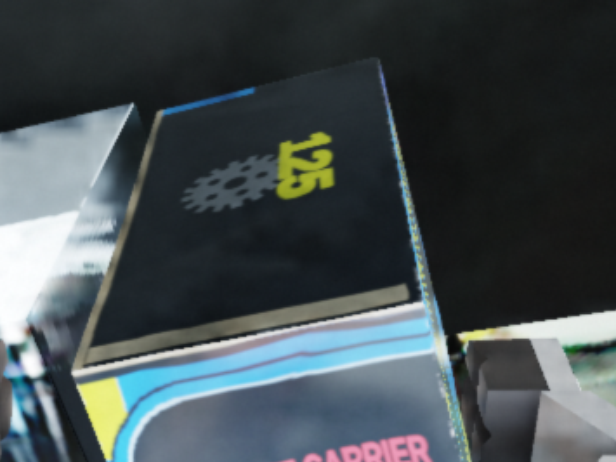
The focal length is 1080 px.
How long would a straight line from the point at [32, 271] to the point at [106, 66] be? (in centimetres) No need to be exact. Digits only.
18
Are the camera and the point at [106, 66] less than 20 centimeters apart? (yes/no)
no
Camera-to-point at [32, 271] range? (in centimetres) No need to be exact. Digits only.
28
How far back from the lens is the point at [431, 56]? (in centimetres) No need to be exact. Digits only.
43
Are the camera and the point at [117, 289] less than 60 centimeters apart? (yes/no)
yes
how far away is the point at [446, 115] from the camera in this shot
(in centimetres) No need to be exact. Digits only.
44
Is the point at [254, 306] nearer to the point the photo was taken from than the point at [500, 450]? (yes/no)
no
